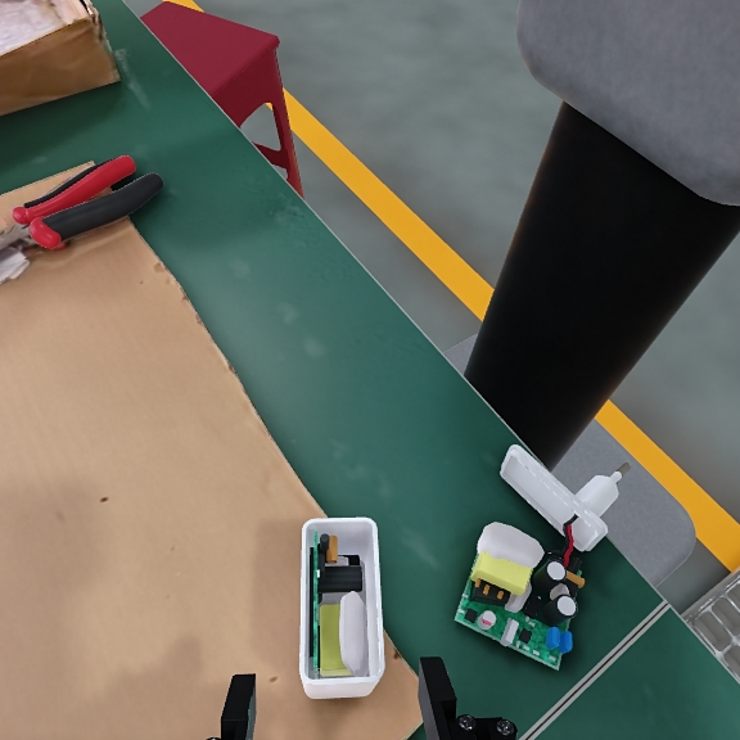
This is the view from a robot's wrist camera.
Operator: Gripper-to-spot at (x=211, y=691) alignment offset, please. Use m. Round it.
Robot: left: 0.05 / down: 0.04
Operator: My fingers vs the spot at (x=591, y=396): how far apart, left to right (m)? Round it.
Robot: right: 0.21
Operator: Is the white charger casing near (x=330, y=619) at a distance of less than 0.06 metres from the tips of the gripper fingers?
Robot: yes
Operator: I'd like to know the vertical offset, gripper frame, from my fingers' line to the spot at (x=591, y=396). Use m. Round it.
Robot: up: 0.03
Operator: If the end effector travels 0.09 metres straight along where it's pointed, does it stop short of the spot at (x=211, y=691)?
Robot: no
